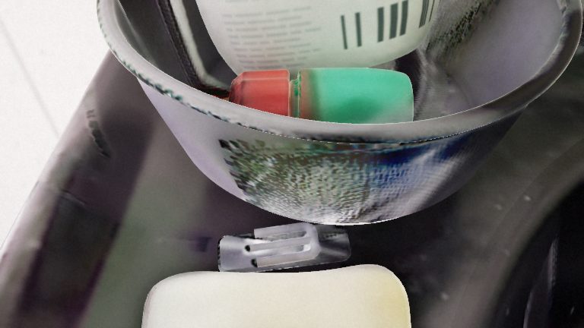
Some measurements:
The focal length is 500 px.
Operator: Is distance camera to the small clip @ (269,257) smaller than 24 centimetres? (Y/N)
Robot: Y.
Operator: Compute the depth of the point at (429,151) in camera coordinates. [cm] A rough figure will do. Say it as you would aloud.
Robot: Thirteen centimetres.
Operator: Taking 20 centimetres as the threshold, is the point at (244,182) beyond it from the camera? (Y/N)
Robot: N.
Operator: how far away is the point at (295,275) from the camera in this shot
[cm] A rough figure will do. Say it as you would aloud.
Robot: Sixteen centimetres.
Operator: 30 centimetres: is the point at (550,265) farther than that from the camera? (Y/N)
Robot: N.
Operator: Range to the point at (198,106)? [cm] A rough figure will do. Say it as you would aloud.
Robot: Twelve centimetres.
